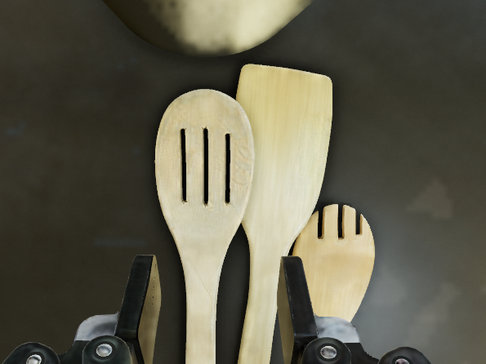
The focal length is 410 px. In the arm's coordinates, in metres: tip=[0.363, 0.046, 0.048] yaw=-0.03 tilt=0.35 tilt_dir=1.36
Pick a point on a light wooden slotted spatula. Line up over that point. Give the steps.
Light wooden slotted spatula: at (203, 109)
Spot straight below the gripper: (210, 214)
Offset right in the image: about -0.003 m
Offset up in the image: about 0.062 m
Image right, in the arm's axes = (cos(yaw), sin(yaw)) = (cos(-0.03), sin(-0.03)) = (1.000, -0.030)
Image up, in the arm's axes = (-sin(yaw), cos(yaw)) = (0.030, 1.000)
Move = offset right * image right + offset up * image up = -0.003 * (1.000, -0.030) + 0.062 * (0.030, 1.000) = (-0.001, 0.062) m
Target = tip + move = (0.363, 0.046) + (-0.001, 0.062) = (0.362, 0.108) m
Length of the move = sqrt((-0.001)^2 + 0.062^2) = 0.062 m
Already lined up (within 0.02 m)? 0.062 >= 0.02, so no
